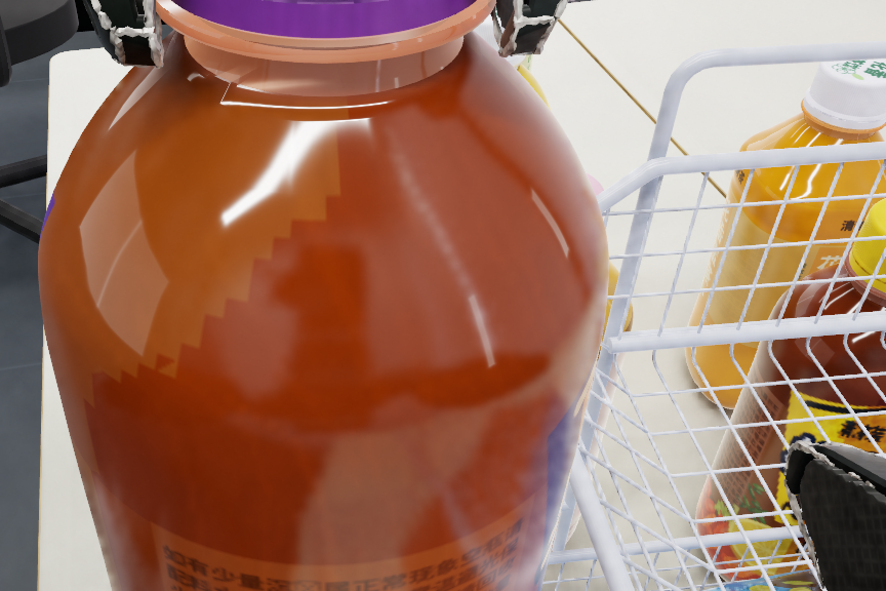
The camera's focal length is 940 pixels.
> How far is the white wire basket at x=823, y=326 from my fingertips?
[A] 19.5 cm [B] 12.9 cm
A
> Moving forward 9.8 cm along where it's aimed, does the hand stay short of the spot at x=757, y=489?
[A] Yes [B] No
A
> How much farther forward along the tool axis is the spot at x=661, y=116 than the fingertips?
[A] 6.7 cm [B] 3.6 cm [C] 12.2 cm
C
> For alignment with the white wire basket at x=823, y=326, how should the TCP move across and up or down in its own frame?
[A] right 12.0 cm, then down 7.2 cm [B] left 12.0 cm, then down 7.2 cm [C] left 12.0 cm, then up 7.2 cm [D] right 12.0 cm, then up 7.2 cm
A
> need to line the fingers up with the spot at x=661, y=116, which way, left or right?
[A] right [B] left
A
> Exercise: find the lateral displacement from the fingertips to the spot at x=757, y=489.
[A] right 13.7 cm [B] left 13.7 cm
A
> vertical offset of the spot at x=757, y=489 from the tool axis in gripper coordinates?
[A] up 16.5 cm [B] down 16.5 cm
B
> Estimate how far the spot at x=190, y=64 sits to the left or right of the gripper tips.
left 1.6 cm
